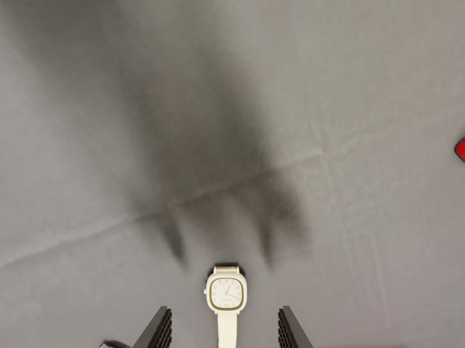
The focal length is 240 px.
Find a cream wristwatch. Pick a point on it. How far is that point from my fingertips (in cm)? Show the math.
Where the fingertips would meet: at (225, 320), depth ~ 15.2 cm
Cream wristwatch: at (224, 302), depth ~ 20.1 cm
Ahead = object depth - fingertip depth = 20.1 - 15.2 = 4.9 cm
Right of the fingertips ~ -0.2 cm
Down from the fingertips ~ 1.5 cm
Total distance = sqrt(ahead**2 + right**2 + down**2) = sqrt(4.9**2 + (-0.2)**2 + 1.5**2) = 5.1 cm
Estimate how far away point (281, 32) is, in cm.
15.6
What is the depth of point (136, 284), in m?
0.22
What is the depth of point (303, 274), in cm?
21.4
